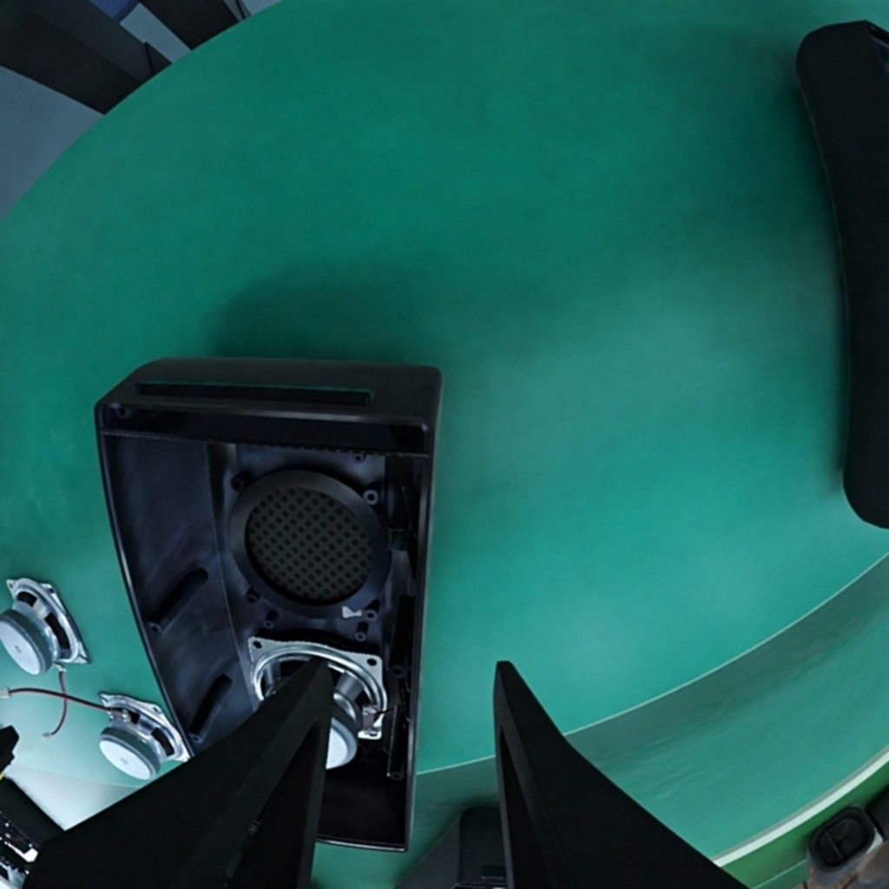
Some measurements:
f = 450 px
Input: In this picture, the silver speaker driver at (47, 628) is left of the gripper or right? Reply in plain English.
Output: Relative to my fingers, the silver speaker driver at (47, 628) is on my left.
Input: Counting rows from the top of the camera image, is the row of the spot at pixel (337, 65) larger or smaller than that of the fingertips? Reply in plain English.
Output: The row number is smaller for the spot at pixel (337, 65).
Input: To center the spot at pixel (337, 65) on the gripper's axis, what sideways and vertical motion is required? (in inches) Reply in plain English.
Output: The sideways and vertical offset from the gripper's axis to the spot at pixel (337, 65) is 1.4 inches left and 7.0 inches up.
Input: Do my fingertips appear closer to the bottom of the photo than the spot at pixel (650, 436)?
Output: Yes.
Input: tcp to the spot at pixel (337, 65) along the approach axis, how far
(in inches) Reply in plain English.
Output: The forward distance from the fingertips along the tool axis to the spot at pixel (337, 65) is 4.1 inches.
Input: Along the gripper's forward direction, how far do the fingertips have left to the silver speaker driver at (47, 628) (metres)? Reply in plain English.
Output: To be level with the silver speaker driver at (47, 628), the gripper must still advance 0.060 metres.
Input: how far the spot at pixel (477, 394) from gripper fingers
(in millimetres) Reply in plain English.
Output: Right now, the spot at pixel (477, 394) is 102 millimetres from the gripper tips.
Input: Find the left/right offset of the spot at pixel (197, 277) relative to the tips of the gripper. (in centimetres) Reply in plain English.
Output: The left/right gap between the gripper fingers and the spot at pixel (197, 277) measures 9.0 centimetres left.
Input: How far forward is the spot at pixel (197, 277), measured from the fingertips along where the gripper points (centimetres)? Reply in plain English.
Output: Measured along the approach axis, the fingertips are short of the spot at pixel (197, 277) by 9.5 centimetres.
